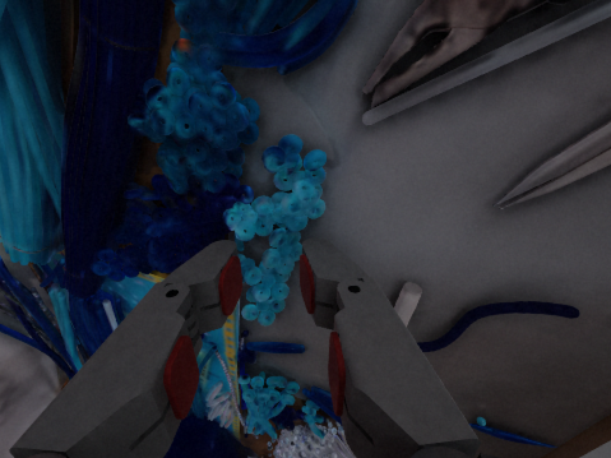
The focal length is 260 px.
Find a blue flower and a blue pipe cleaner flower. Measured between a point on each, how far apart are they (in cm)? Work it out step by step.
Blue flower: at (286, 144), depth ≈ 14.5 cm
Blue pipe cleaner flower: at (213, 114), depth ≈ 14.8 cm
Gap in the image plane ≈ 4.5 cm
Depth gap = 14.8 − 14.5 = 0.3 cm
Total distance = √(gap in the image plane² + depth gap²) = √(4.5² + 0.3²) = 4.5 cm
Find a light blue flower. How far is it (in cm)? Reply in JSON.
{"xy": [285, 245], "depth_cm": 18.8}
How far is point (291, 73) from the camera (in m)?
0.147
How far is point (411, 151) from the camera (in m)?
0.145
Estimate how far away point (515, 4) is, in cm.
9.8
